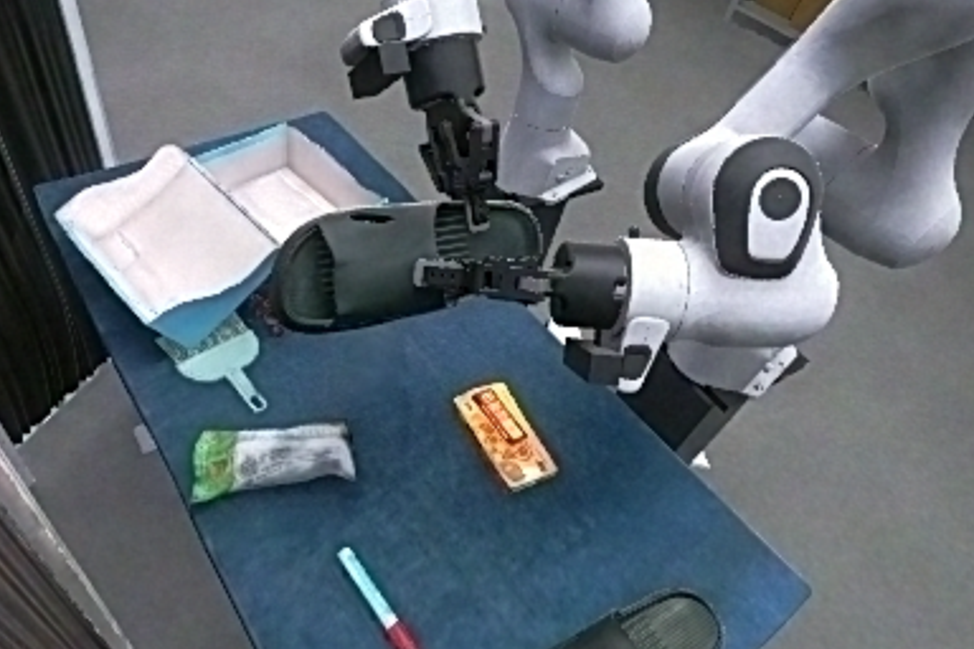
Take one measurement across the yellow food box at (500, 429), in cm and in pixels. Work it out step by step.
Actual span ≈ 15.6 cm
Edge pixels: (475, 388), (533, 483)
Span in pixels = √((533 − 475)² + (483 − 388)²) = 111 px
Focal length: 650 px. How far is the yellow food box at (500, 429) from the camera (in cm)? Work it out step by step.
Depth = focal length × actual span ÷ span in pixels = 650 × 15.6 ÷ 111 = 91.4 cm
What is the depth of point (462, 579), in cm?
74.7
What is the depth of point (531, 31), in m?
1.06
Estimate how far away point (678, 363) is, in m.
1.00
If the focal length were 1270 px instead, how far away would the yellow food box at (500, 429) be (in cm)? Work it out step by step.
Depth = focal length × actual span ÷ span in pixels = 1270 × 15.6 ÷ 111 = 178.5 cm
